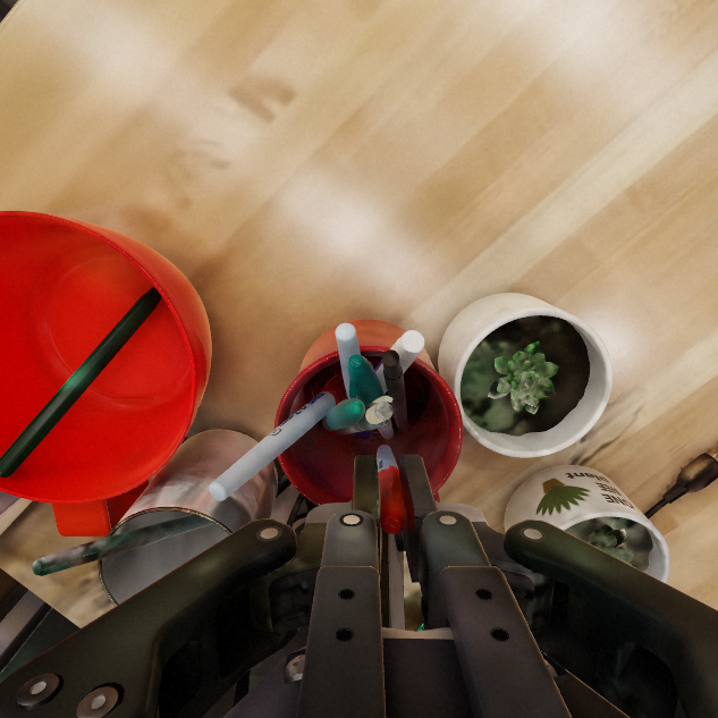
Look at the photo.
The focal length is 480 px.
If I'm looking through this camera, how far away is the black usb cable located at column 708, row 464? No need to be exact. Roughly 31 cm
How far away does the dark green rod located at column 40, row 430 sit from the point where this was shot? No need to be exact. Roughly 24 cm
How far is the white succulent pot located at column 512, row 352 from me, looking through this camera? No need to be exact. Roughly 26 cm
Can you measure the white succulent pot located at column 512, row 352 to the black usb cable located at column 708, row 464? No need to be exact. Roughly 16 cm
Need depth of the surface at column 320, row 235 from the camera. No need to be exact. Roughly 28 cm
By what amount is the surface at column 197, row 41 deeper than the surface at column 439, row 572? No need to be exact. Roughly 15 cm
